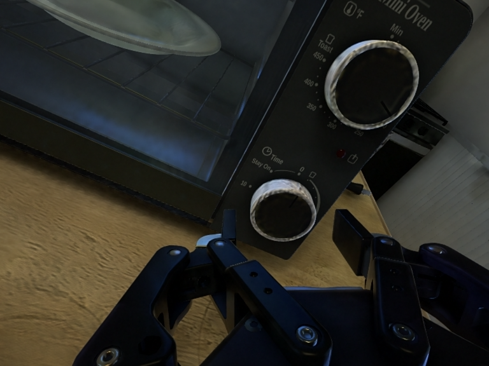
**100 mm forward along the gripper axis — would that still leave it short of the power cord? True or false?**
True

**Distance the end effector must still advance to draw even with point [330, 112] (millimeters)? Number only.**
6

**Please report the up or down distance, in the wrist camera image, between the gripper's pointing line and point [34, 173]. I need it in millimeters.**
up by 21

**What lateral offset do the fingertips have to make up to be aligned with the power cord (millimeters)?**
right by 138

**Along the approach direction, how far is point [34, 173] past the fingertips (millimeters)? Number only.**
43

**To center the gripper on point [0, 112], go left or right?**
left

**lateral delta fingertips to point [34, 173]
I need it in millimeters.**
left by 175

